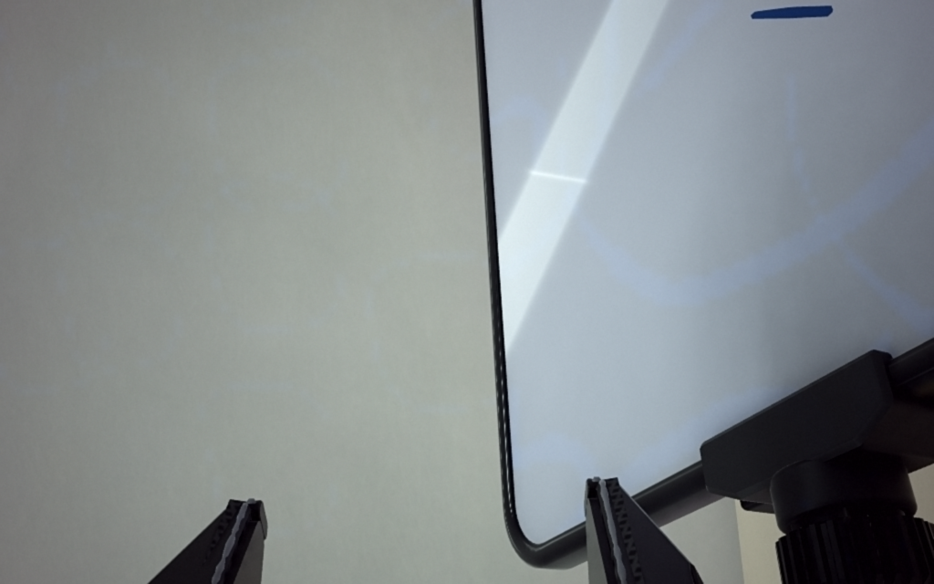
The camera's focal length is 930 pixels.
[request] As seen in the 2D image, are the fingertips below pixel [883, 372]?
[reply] Yes.
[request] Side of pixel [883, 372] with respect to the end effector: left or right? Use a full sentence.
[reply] Compared with the jaws, pixel [883, 372] is off to the right.
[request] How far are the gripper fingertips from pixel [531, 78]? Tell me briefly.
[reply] Distance from the fingertips to pixel [531, 78]: 0.13m.
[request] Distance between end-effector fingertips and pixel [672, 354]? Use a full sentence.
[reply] The Euclidean distance from the gripper fingertips to pixel [672, 354] is 0.05m.
